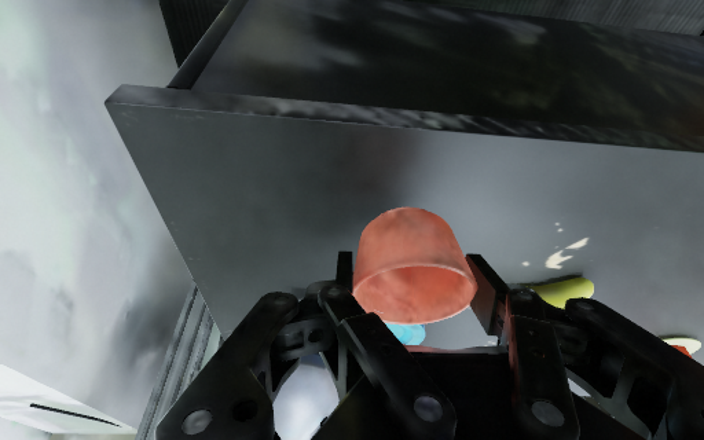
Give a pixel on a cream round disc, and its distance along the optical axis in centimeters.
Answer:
(690, 347), 38.3 centimeters

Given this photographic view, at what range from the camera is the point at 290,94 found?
184 millimetres

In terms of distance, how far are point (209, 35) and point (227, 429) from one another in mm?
229

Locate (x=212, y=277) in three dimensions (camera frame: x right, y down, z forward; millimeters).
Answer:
(-113, 46, 266)

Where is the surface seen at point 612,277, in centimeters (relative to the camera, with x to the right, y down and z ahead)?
(21.8, 4.8, 27.5)

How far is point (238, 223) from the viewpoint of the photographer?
0.714 ft

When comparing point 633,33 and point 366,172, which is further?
point 633,33

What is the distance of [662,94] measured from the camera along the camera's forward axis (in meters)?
0.239

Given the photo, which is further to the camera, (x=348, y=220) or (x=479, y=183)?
(x=348, y=220)

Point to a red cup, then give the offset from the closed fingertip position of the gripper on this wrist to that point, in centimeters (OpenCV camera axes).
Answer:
(396,288), offset (-0.3, 1.4, 1.4)

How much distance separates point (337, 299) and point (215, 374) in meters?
0.045

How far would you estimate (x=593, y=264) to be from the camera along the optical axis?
10.25 inches

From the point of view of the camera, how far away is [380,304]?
176 millimetres

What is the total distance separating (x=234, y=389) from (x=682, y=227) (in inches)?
11.78

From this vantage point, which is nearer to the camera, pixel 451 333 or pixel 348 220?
pixel 348 220

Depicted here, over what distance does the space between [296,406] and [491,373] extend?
0.326m

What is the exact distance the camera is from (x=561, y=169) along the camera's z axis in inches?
7.35

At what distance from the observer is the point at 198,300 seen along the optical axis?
25.01 inches

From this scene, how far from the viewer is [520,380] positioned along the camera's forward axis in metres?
0.077
